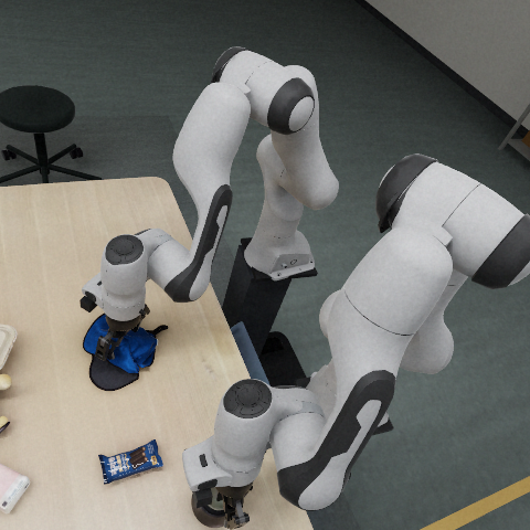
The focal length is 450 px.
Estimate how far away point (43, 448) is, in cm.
91.6
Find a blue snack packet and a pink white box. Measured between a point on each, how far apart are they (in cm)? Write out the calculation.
Blue snack packet: at (125, 464), depth: about 90.4 cm
Pink white box: at (0, 494), depth: about 82.8 cm
Offset across the image: about 20.7 cm
Depth offset = 90.4 - 82.8 = 7.6 cm
Total distance = sqrt(offset across the image^2 + depth offset^2) = sqrt(20.7^2 + 7.6^2) = 22.1 cm
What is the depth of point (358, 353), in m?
0.57
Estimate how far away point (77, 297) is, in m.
1.17
